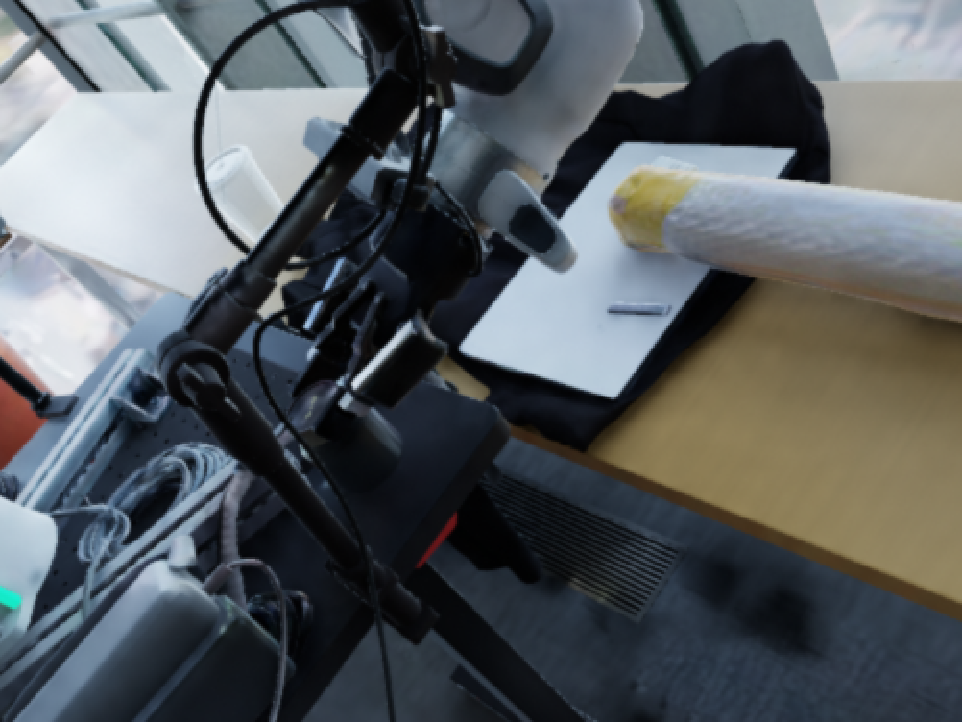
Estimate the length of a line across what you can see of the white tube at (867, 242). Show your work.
True span ~ 7.8 cm
Opposite edges: (859, 297), (876, 190)
Span in the image = sqrt((876 - 859)**2 + (297 - 190)**2) = 108 px
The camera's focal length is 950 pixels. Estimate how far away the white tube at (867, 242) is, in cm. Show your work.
Depth = focal length * true span / span in the image = 950 * 7.8 / 108 = 68.6 cm
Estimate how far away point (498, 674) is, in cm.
113.8
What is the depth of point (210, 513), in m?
0.715
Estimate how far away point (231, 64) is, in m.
2.018
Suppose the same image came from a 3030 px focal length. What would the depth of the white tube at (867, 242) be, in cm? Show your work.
Depth = focal length * true span / span in the image = 3030 * 7.8 / 108 = 218.8 cm
